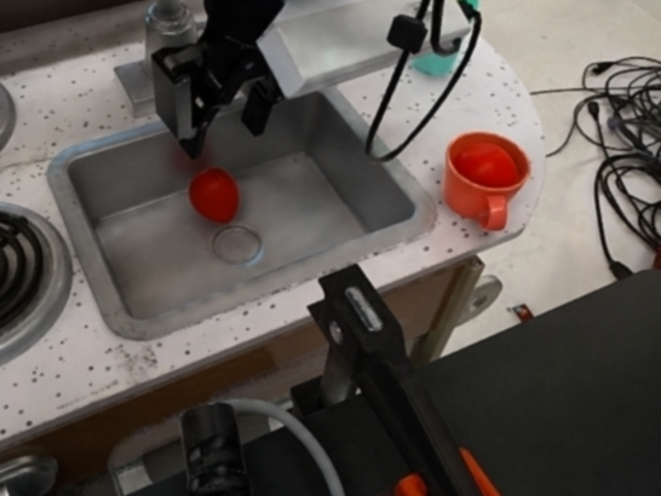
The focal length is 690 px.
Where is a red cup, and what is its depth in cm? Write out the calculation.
Pixel: (470, 199)
Opposite edges: (462, 216), (500, 135)
Size in pixels = sqrt((500 - 462)^2 + (216 - 135)^2) = 89 px
Real size ≈ 6.6 cm
Depth = focal length * real size / size in pixels = 690 * 6.6 / 89 = 51.2 cm
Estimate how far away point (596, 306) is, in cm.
29.3
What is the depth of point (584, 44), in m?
1.60
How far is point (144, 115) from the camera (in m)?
0.57
